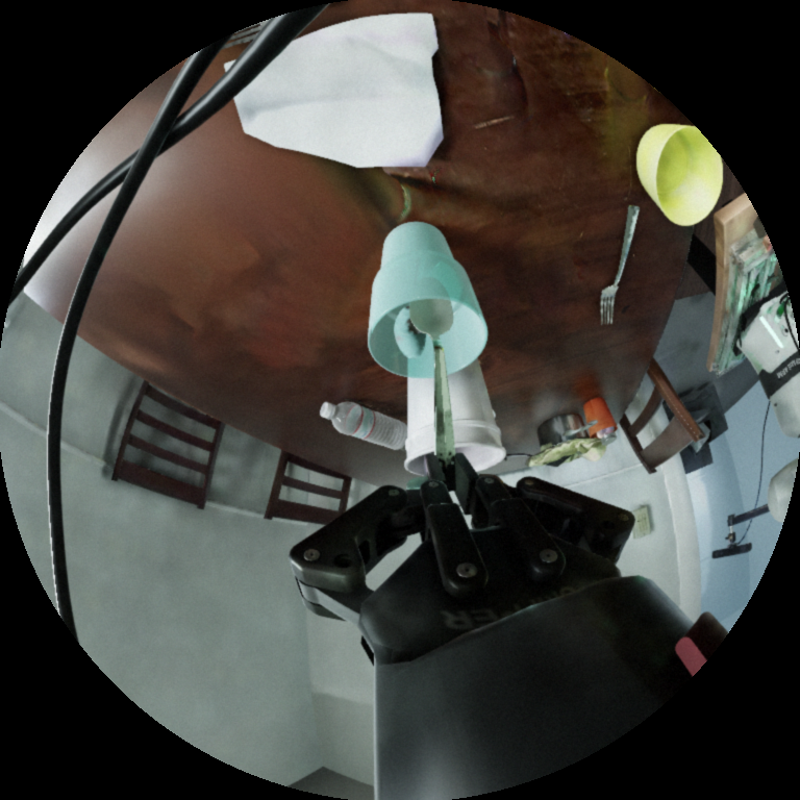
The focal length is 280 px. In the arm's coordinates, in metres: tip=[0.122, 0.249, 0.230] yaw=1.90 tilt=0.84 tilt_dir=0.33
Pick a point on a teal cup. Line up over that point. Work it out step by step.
Teal cup: pixel (407, 255)
Where the gripper would land: (417, 263)
Error right in the image: about -0.017 m
Error up in the image: about 0.055 m
Image right, in the arm's axes = (cos(yaw), sin(yaw)) = (cos(1.90), sin(1.90)) = (-0.323, 0.946)
Image up, in the arm's axes = (-sin(yaw), cos(yaw)) = (-0.946, -0.323)
Move = error right * image right + error up * image up = -0.017 * (-0.323, 0.946) + 0.055 * (-0.946, -0.323) = (-0.047, -0.034) m
Target = tip + move = (0.122, 0.249) + (-0.047, -0.034) = (0.075, 0.215) m
Distance to move = sqrt((-0.047)^2 + (-0.034)^2) = 0.058 m
Lined up before the move (within 0.02 m)? 0.058 >= 0.02, so no
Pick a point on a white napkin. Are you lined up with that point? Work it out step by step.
White napkin: pixel (364, 117)
Where the gripper would land: (417, 263)
Error right in the image: about -0.053 m
Error up in the image: about 0.155 m
Image right, in the arm's axes = (cos(yaw), sin(yaw)) = (cos(1.90), sin(1.90)) = (-0.323, 0.946)
Image up, in the arm's axes = (-sin(yaw), cos(yaw)) = (-0.946, -0.323)
Move = error right * image right + error up * image up = -0.053 * (-0.323, 0.946) + 0.155 * (-0.946, -0.323) = (-0.130, -0.100) m
Target = tip + move = (0.122, 0.249) + (-0.130, -0.100) = (-0.008, 0.149) m
Distance to move = sqrt((-0.130)^2 + (-0.100)^2) = 0.164 m
Lined up (within 0.02 m)? 0.164 >= 0.02, so no
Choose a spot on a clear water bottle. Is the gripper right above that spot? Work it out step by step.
Clear water bottle: pixel (367, 424)
Where the gripper would land: (417, 263)
Error right in the image: about -0.072 m
Error up in the image: about -0.313 m
Image right, in the arm's axes = (cos(yaw), sin(yaw)) = (cos(1.90), sin(1.90)) = (-0.323, 0.946)
Image up, in the arm's axes = (-sin(yaw), cos(yaw)) = (-0.946, -0.323)
Move = error right * image right + error up * image up = -0.072 * (-0.323, 0.946) + (-0.313) * (-0.946, -0.323) = (0.319, 0.033) m
Target = tip + move = (0.122, 0.249) + (0.319, 0.033) = (0.441, 0.282) m
Distance to move = sqrt(0.319^2 + 0.033^2) = 0.321 m
Lined up (within 0.02 m)? 0.321 >= 0.02, so no
